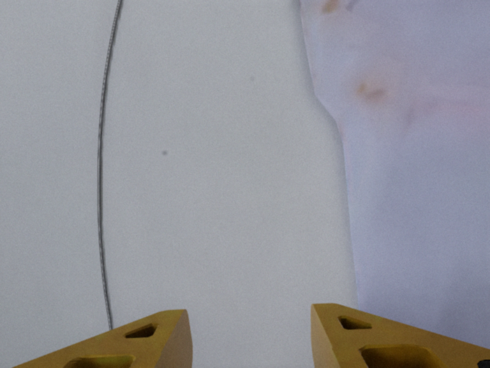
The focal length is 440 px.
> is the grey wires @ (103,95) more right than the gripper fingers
No.
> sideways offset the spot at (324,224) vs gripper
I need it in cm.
right: 3.0
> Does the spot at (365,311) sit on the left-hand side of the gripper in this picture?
No.
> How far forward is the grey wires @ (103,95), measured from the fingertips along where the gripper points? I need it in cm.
8.6
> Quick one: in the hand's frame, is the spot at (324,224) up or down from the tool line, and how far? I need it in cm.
down: 2.0
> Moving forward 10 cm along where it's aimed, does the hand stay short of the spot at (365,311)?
No.
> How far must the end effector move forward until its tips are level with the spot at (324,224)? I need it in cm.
7.1
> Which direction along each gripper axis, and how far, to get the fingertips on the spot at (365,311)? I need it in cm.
right: 4.7, down: 5.1, forward: 5.8
